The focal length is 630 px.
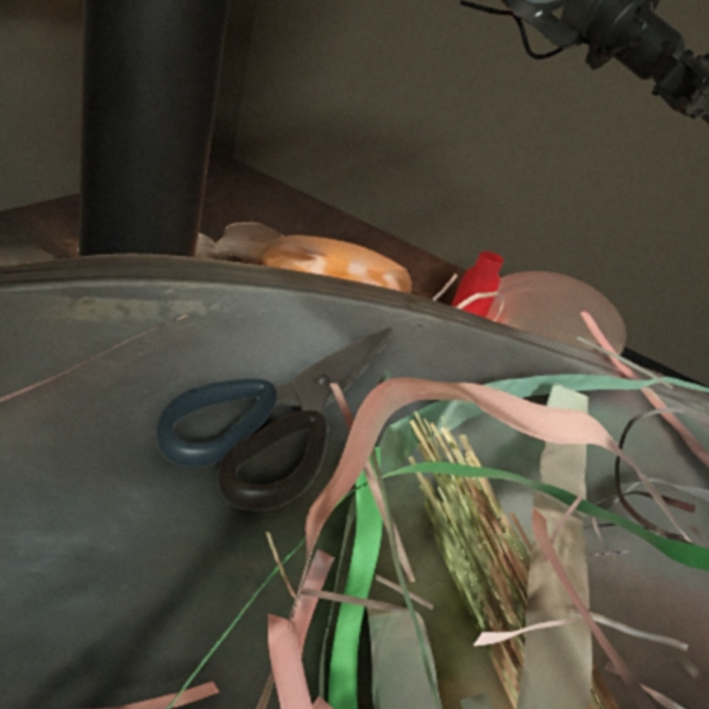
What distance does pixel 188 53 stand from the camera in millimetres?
576

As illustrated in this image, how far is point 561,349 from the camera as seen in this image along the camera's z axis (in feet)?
1.692

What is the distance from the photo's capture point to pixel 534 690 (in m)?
0.206

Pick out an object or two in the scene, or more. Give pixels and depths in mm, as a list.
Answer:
- scissors (174,450): 301 mm
- pink strip (491,399): 246 mm

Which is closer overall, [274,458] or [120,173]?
[274,458]

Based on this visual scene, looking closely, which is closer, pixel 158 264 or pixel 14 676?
pixel 14 676

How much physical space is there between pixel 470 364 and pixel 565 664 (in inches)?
10.42

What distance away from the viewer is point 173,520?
0.932ft

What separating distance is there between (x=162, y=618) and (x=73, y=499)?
7.2cm

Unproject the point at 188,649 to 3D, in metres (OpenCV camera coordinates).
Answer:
(-0.063, 0.112, 0.239)

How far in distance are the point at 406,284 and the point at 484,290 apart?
0.273 metres

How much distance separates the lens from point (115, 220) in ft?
2.135

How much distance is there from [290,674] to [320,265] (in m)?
1.757

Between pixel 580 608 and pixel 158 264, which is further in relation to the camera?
pixel 158 264

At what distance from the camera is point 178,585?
25.9 centimetres

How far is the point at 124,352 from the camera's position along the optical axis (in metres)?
0.370

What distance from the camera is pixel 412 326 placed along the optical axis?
48.4cm

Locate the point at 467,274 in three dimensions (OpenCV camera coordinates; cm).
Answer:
(32.4, -22.8, 182.0)
